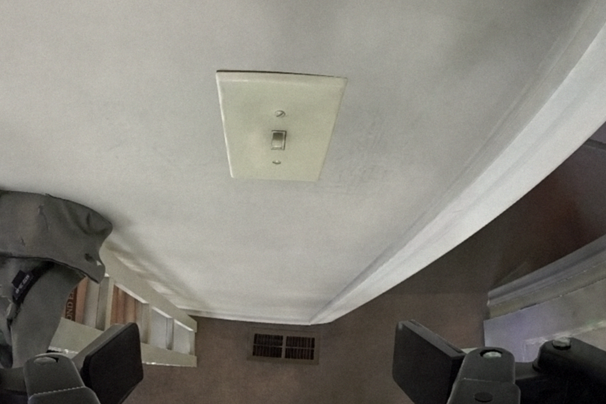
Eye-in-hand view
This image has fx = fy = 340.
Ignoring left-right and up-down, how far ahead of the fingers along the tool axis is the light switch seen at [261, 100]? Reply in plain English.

To be level with the light switch seen at [261, 100], the gripper must still advance 3.3 in.

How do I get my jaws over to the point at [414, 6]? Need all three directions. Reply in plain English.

For the jaws to reach the point at [414, 6], they need to travel 2.9 in to the right, 5.7 in up and 0.6 in forward.

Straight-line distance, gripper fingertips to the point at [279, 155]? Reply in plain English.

The point at [279, 155] lies roughly 6.5 in from the fingertips.

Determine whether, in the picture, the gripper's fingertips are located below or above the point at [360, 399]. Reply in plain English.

The gripper's fingertips appear above the point at [360, 399] in the picture.

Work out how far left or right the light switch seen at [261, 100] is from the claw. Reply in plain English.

Relative to the jaws, the side-to-side position of the light switch seen at [261, 100] is 0.1 in to the left.

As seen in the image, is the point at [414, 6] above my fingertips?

Yes.

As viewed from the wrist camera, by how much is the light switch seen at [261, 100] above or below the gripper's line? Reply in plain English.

To line the gripper up with the light switch seen at [261, 100] in its own frame, it must move 4.5 in up.

